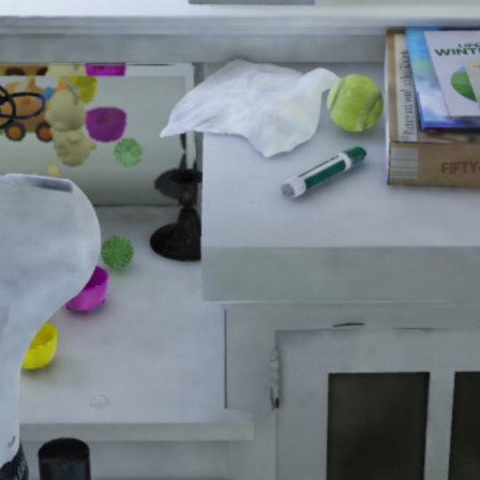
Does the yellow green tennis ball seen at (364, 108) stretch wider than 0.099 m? nope
